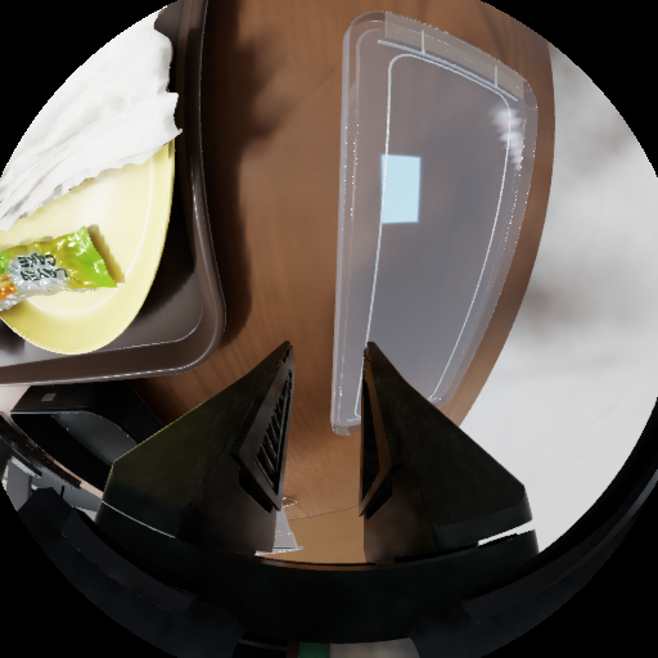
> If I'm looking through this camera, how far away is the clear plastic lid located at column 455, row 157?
~0.107 m.
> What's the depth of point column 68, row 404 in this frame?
~0.104 m.
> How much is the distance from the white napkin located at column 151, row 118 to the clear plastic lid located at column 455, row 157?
~0.147 m.
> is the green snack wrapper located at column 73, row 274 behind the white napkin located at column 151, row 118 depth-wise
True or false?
True.
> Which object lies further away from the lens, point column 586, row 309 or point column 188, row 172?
Point column 586, row 309.
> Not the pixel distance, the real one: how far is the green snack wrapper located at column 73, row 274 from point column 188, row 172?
~0.087 m.
